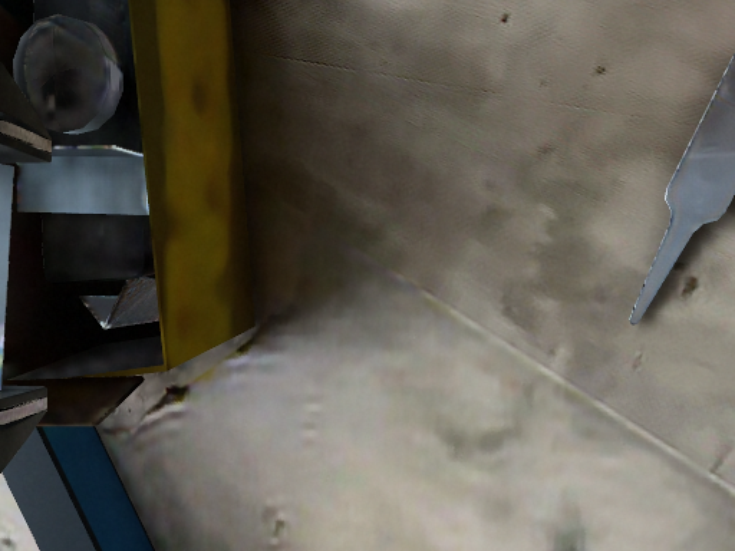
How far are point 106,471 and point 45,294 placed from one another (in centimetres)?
7.9

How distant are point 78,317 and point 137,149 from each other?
0.08 metres

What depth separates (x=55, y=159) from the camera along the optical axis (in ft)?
0.73

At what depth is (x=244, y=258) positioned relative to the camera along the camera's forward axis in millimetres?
246

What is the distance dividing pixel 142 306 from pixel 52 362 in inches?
1.47

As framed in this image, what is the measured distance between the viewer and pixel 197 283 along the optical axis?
0.22 m

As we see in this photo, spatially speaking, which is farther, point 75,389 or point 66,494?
point 66,494

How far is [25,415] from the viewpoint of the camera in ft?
0.48

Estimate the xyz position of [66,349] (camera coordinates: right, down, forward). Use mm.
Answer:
(-109, 27, 254)

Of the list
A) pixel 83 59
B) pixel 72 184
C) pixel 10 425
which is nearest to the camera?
pixel 10 425

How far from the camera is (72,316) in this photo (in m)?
0.26

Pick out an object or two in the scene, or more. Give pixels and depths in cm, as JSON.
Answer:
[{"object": "grey metal file", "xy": [707, 172], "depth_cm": 20.0}]

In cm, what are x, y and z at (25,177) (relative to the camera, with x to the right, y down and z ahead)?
(-11.1, -3.2, 22.7)

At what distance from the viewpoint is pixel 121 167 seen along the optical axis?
21.6 cm

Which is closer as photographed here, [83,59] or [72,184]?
[83,59]

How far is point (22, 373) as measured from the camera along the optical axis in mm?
234

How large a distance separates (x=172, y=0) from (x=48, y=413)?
0.12 m

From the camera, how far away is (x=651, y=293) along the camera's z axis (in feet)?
0.69
